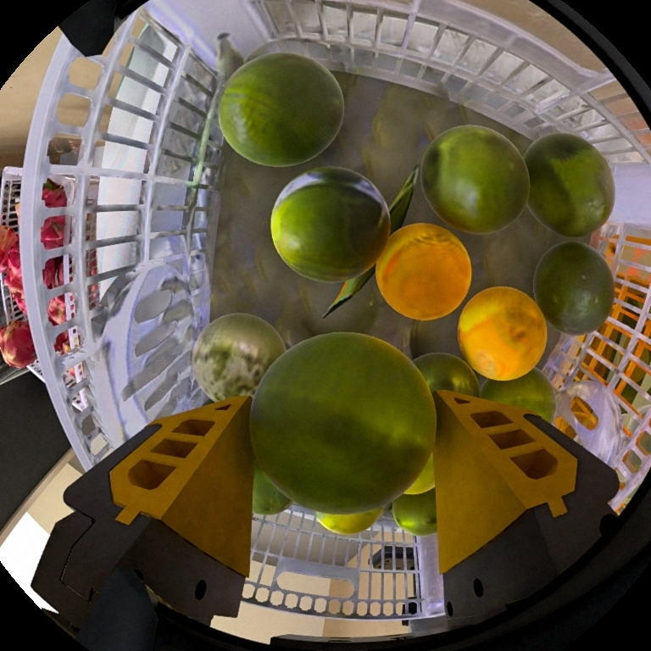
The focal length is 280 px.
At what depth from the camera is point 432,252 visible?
0.375ft

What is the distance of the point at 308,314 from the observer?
0.181 metres

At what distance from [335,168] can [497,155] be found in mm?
73

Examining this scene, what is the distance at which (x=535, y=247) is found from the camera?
0.145 meters

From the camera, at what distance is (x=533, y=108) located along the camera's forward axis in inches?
3.49

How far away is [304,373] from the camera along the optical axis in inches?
2.74

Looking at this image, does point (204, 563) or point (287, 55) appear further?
point (287, 55)

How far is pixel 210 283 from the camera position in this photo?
179 millimetres

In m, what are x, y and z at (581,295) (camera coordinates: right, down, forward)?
(0.139, -0.016, 0.104)

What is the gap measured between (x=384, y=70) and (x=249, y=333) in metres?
0.177

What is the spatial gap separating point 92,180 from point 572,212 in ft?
1.739

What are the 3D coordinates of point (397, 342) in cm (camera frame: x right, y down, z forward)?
(4.9, 1.1, 18.2)

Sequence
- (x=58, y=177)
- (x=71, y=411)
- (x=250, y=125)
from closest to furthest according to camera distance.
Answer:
1. (x=71, y=411)
2. (x=250, y=125)
3. (x=58, y=177)

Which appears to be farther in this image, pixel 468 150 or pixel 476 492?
pixel 468 150

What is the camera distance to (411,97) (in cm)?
12.2

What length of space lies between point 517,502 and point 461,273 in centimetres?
10.4

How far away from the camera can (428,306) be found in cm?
12.3
